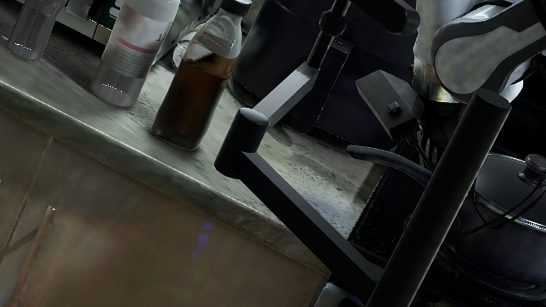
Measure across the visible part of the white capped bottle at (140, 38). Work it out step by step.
True size ~ 6.8 cm
Edge pixels: (113, 26), (160, 47)
Size in pixels = sqrt((160 - 113)**2 + (47 - 26)**2) = 51 px
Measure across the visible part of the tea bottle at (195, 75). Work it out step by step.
True size ~ 6.7 cm
Edge pixels: (178, 67), (224, 88)
Size in pixels = sqrt((224 - 178)**2 + (88 - 67)**2) = 51 px
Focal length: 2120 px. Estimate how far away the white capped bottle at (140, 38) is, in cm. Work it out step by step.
Distance from the camera = focal length * true size / size in pixels = 2120 * 6.8 / 51 = 282.7 cm
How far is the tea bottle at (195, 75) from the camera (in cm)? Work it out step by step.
Distance from the camera = focal length * true size / size in pixels = 2120 * 6.7 / 51 = 278.5 cm
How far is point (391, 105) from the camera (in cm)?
253.2
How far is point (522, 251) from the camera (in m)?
2.62
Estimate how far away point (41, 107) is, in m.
2.74
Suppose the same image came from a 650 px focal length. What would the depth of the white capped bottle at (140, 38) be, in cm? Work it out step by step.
Distance from the camera = focal length * true size / size in pixels = 650 * 6.8 / 51 = 86.7 cm
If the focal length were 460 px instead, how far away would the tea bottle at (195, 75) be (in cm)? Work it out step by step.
Distance from the camera = focal length * true size / size in pixels = 460 * 6.7 / 51 = 60.4 cm
